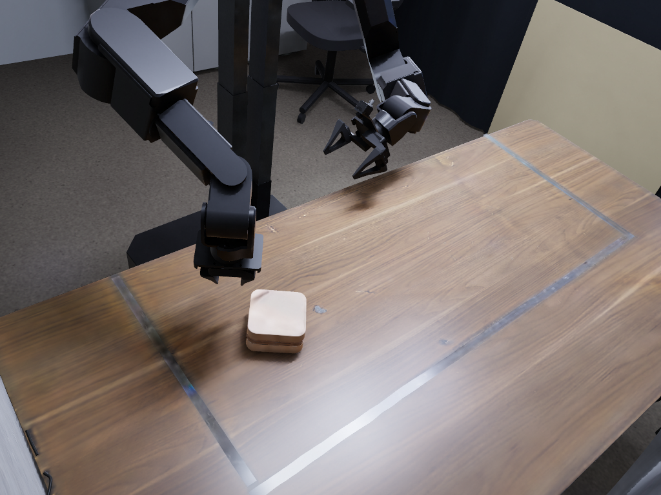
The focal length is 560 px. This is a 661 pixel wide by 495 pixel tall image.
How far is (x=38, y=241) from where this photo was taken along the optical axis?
2.227 m

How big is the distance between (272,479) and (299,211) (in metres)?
0.588

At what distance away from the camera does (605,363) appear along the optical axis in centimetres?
103.5

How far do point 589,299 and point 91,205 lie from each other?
79.54 inches

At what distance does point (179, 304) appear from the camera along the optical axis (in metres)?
1.001

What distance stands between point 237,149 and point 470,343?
0.860m

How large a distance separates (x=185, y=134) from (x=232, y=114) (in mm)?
707

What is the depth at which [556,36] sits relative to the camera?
2.668m

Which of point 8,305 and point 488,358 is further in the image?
point 8,305

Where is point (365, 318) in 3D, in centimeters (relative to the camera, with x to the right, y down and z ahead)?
(6.3, 13.0, 103.6)

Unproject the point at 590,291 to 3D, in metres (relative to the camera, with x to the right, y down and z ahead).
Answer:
(0.539, 0.091, 1.167)

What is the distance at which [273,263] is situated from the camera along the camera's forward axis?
1.104 meters

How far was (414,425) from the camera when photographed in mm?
891

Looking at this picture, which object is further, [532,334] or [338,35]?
[338,35]

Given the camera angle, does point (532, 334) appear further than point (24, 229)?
No

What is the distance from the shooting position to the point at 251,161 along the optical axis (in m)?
1.679

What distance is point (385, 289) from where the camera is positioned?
3.587ft
